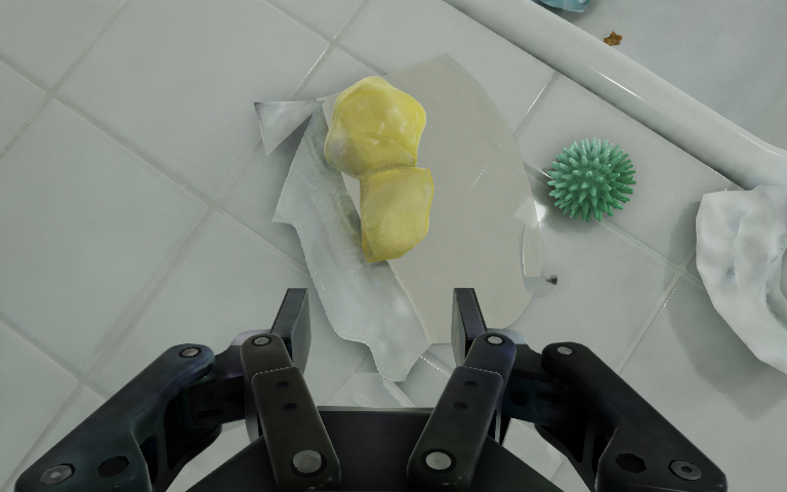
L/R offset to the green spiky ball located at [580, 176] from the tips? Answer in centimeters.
Close to 9.4cm right.
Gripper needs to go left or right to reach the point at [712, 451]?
Pretty sure it's right.
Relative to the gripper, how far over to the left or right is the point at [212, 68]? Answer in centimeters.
About 9.6cm left.
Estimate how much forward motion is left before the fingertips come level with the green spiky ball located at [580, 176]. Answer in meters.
0.080m from the fingertips.
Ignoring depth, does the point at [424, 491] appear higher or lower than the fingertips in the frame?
The point at [424, 491] is lower in the frame.
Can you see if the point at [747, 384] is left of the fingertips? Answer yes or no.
no
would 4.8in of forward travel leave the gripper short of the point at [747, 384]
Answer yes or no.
no
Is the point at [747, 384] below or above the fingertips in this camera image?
The point at [747, 384] appears below the fingertips in the camera image.
